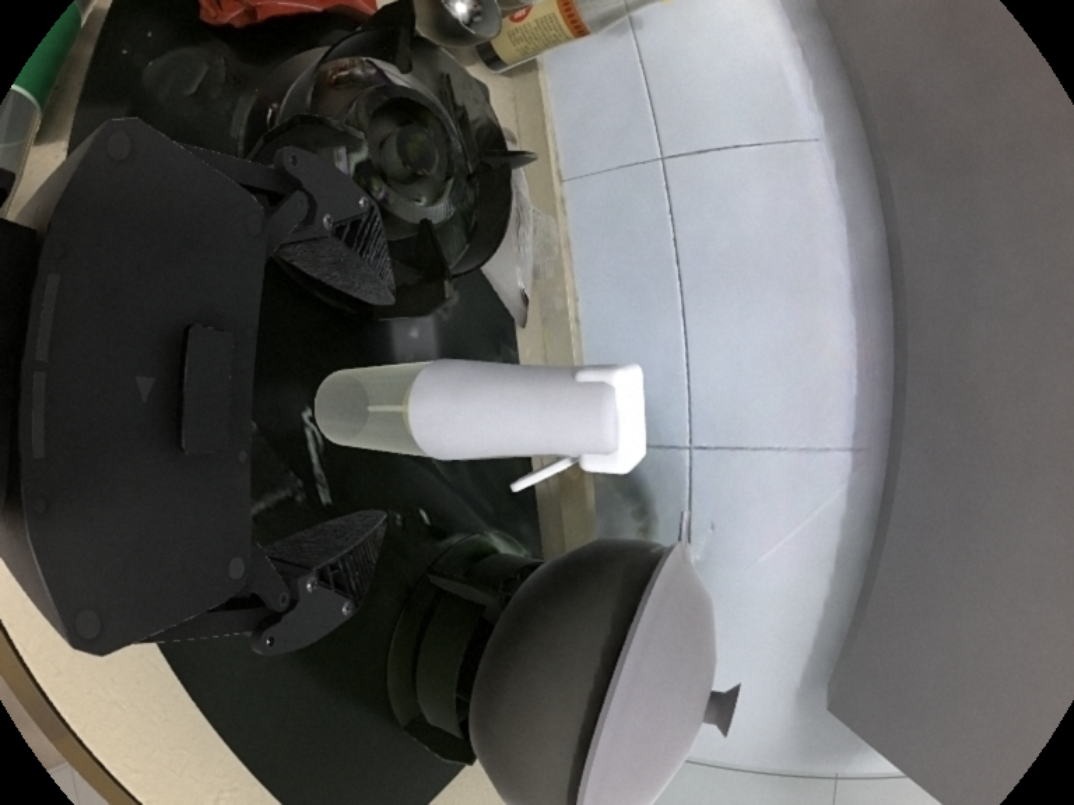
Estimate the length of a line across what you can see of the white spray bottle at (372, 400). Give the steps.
Actual size ~ 4.5 cm
Opposite edges: (372, 367), (372, 449)
Apparent size = 449 - 367 = 82 px
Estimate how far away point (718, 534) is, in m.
0.447
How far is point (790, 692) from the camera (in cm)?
42.3
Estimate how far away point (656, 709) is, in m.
0.194
